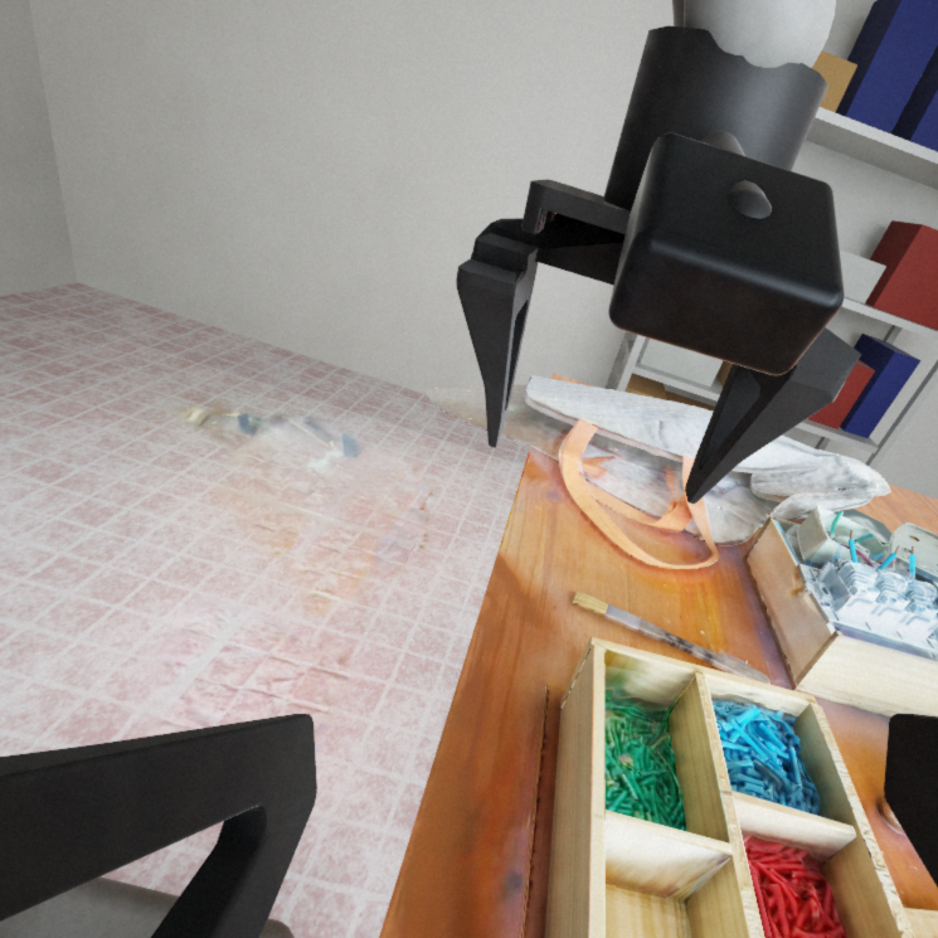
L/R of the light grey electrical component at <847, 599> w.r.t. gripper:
right
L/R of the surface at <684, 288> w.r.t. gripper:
right
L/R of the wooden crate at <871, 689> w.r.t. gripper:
right
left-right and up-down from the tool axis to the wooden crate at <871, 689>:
23.1 cm right, then 12.4 cm down
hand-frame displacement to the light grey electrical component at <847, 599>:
21.0 cm right, then 5.7 cm down, then 30.4 cm forward
